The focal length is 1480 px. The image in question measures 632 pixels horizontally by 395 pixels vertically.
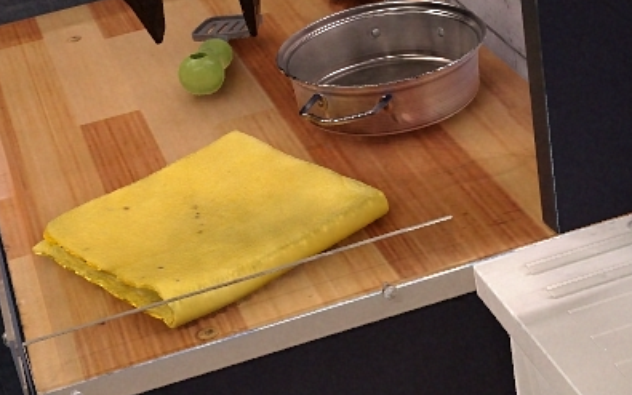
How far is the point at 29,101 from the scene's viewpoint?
752 millimetres

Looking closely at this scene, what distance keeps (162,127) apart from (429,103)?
0.134 m

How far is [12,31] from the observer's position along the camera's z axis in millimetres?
847

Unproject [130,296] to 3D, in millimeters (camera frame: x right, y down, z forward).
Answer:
(-70, 37, 559)

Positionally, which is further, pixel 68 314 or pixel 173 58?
pixel 173 58

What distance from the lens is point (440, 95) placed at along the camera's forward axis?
64.5 centimetres

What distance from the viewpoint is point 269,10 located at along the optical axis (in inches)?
31.96

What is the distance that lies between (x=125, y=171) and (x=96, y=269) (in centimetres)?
10.0

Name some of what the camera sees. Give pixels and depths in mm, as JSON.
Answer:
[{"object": "silver pan", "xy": [424, 59], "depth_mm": 713}]

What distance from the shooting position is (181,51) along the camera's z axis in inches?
30.64

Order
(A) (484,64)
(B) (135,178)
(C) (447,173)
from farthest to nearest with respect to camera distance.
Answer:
(A) (484,64) → (B) (135,178) → (C) (447,173)

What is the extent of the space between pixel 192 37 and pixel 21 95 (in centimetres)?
9.2

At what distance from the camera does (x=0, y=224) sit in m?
0.637

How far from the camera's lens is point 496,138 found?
634mm

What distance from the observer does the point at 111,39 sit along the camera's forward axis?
0.811 metres

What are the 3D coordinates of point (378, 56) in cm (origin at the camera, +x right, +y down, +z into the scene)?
(3.0, -6.9, 72.0)

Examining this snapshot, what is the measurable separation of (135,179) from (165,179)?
33mm
